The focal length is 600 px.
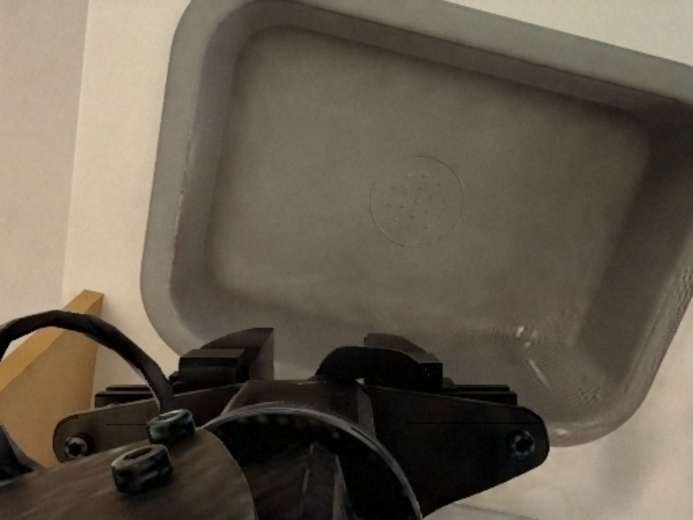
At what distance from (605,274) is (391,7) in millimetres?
181

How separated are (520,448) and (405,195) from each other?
21.1cm

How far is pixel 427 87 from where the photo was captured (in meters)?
0.302

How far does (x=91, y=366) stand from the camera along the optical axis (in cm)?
28.0

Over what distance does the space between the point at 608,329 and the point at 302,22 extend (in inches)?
8.34

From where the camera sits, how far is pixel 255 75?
299 millimetres

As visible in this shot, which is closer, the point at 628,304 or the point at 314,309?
the point at 628,304

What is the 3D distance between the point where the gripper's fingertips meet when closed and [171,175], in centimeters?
11.4

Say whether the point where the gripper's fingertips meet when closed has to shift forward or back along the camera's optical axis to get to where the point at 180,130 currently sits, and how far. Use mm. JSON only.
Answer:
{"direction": "forward", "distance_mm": 57}

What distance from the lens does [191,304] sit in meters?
0.289

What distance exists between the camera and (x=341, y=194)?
32.0 centimetres

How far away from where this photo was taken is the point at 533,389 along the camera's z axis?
1.030 ft

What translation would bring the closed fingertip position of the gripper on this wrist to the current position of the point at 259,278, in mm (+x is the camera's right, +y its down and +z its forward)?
(-39, -24, 145)

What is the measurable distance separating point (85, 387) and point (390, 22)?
0.211 m

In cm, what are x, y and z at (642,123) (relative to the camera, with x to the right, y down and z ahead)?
(14.5, -6.7, 29.4)

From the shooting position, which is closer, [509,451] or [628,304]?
[509,451]

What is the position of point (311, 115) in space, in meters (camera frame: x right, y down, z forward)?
(-0.018, -0.074, 0.307)

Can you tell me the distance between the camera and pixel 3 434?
7.5 cm

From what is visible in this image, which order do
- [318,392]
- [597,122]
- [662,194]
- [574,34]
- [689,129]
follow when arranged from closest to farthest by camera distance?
[318,392], [574,34], [689,129], [662,194], [597,122]

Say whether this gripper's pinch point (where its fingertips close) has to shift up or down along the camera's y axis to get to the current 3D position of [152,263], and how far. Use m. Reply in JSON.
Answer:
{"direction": "up", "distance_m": 0.032}

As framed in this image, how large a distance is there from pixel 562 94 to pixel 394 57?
0.084 metres

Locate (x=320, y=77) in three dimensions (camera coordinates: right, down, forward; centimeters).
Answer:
(-1.3, -9.2, 30.2)

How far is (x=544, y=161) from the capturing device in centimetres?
31.4

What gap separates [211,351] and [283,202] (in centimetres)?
18.2

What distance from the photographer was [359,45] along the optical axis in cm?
28.7

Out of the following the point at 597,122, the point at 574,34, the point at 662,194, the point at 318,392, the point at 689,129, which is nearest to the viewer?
the point at 318,392
